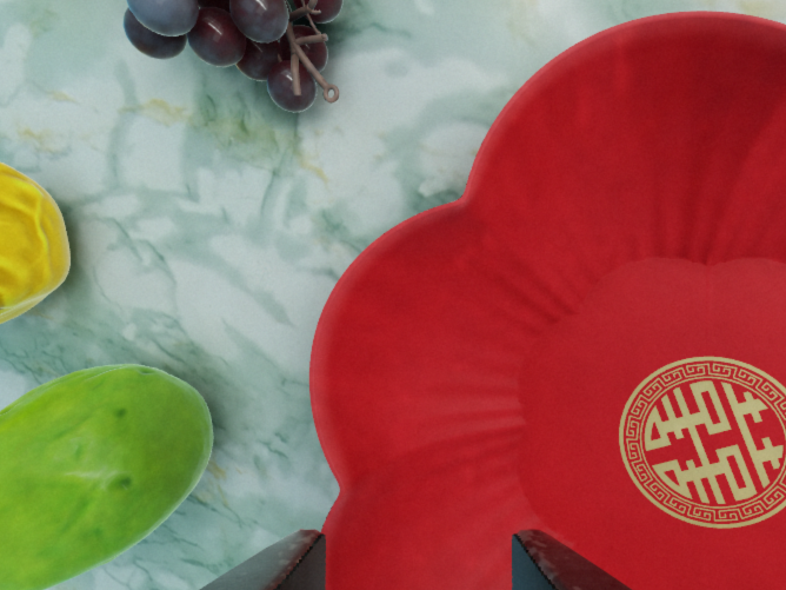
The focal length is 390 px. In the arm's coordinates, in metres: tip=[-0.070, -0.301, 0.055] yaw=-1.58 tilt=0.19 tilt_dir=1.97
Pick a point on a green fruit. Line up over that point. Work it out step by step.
Green fruit: at (57, 448)
Going straight down, the gripper lands at: (459, 383)
Gap right in the picture: about -0.116 m
Gap up in the picture: about -0.010 m
Picture right, in the arm's axes = (cos(yaw), sin(yaw)) = (cos(-1.58), sin(-1.58)) = (-0.009, -1.000)
Picture up, in the arm's axes = (-sin(yaw), cos(yaw)) = (1.000, -0.009)
Move = gap right * picture right + gap up * picture up = -0.116 * (-0.009, -1.000) + (-0.010) * (1.000, -0.009) = (-0.009, 0.116) m
Target = tip + move = (-0.070, -0.301) + (-0.009, 0.116) = (-0.079, -0.185) m
Length of the move = sqrt((-0.009)^2 + 0.116^2) = 0.116 m
Lined up before moving (within 0.02 m)? 0.116 >= 0.02, so no
